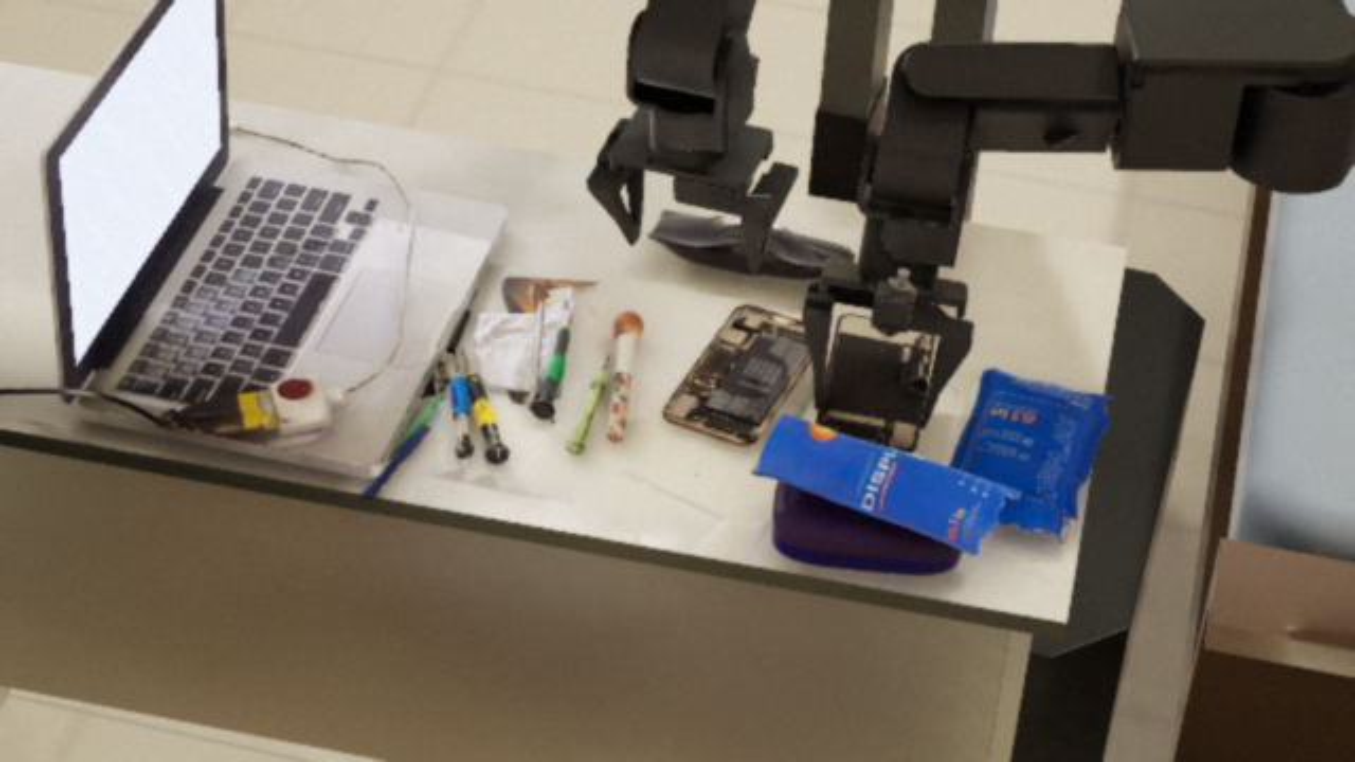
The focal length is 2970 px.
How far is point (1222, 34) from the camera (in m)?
2.039
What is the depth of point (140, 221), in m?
2.180
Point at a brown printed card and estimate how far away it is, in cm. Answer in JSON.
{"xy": [515, 303], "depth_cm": 224.8}
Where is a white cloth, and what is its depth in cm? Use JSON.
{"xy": [498, 358], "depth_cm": 219.4}
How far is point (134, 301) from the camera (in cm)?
220.4
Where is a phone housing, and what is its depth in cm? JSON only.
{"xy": [691, 418], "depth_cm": 215.3}
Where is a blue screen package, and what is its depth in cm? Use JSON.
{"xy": [1030, 443], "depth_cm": 212.5}
